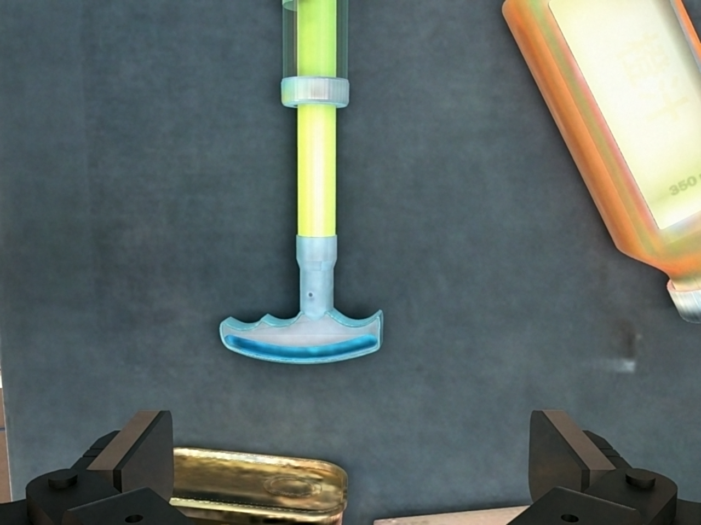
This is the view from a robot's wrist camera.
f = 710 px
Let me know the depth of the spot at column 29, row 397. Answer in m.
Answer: 0.346
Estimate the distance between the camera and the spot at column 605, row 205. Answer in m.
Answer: 0.310
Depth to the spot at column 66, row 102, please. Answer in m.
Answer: 0.328
